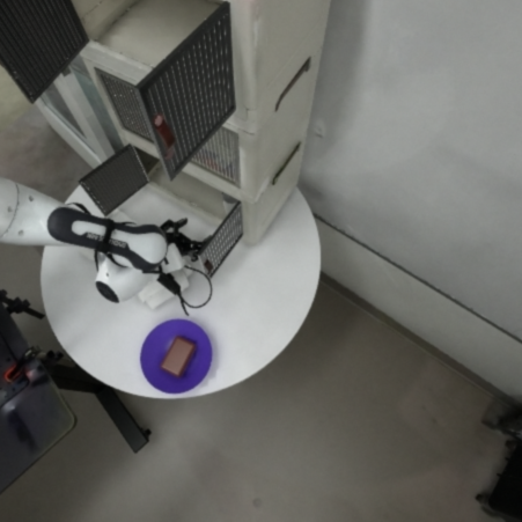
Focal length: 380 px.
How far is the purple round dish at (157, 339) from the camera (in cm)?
101.2
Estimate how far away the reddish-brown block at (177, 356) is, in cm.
99.6
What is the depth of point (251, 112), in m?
0.68
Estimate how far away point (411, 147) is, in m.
0.90
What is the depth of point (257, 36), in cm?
54.5
